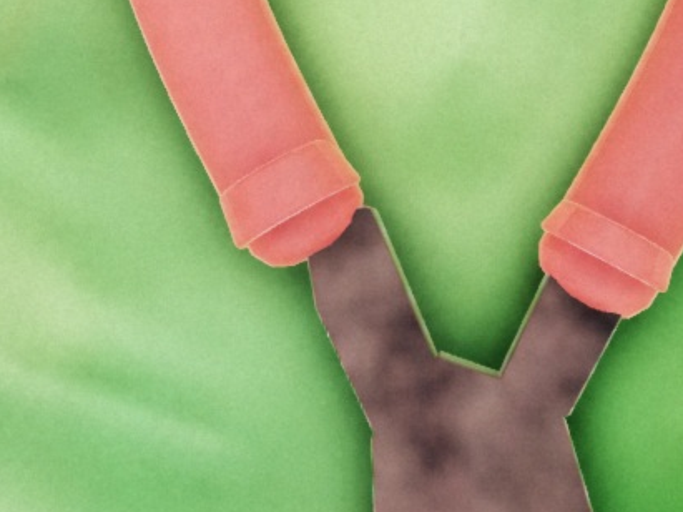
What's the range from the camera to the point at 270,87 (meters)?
0.183 meters.
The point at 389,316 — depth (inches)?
7.3 inches.
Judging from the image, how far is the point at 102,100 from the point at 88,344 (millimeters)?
32 millimeters.
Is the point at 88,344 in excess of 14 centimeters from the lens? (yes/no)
Yes.
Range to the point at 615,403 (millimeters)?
192 millimeters.
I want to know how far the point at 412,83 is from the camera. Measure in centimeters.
19.4 centimeters.
